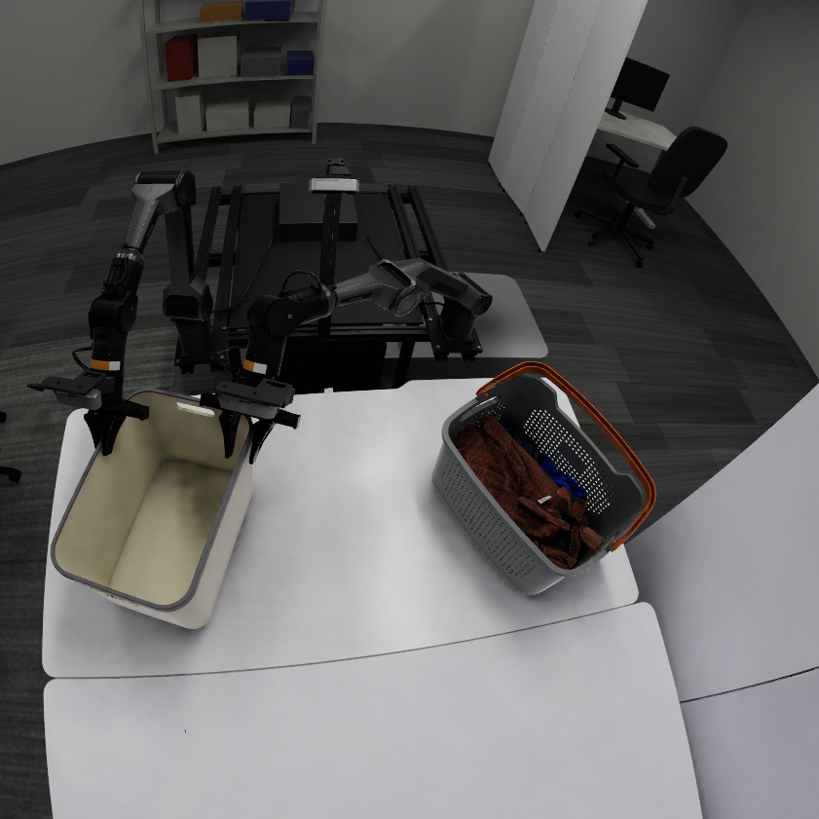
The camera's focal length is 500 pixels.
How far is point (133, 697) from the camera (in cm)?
74.5
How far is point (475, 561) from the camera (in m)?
0.957
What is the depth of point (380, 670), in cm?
83.5
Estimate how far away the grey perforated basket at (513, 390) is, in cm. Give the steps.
Actual size ≈ 34.1 cm
Edges: (467, 535), (606, 420)
Apparent size = sqrt((606 - 467)^2 + (535 - 420)^2) = 180 px
Depth = focal length * actual size / apparent size = 500 * 34.1 / 180 = 94.7 cm
